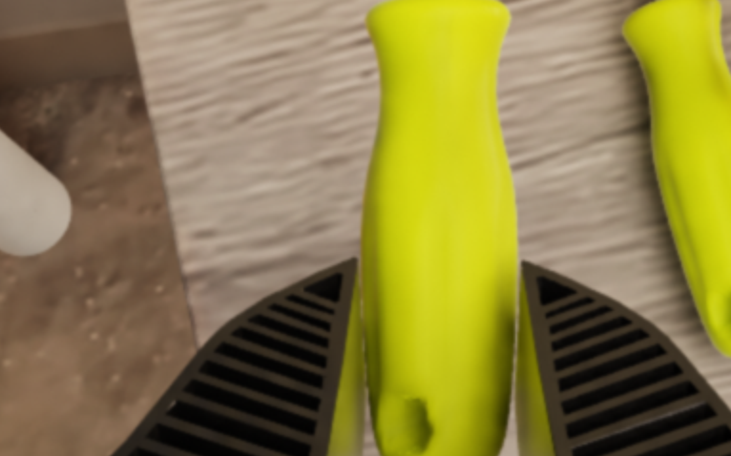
the yellow-green screwdriver at [462, 393] camera distance = 6 in
the spot at [396, 447] camera distance = 6 in
the spot at [241, 289] camera distance = 12 in
the spot at [369, 289] camera distance = 6 in
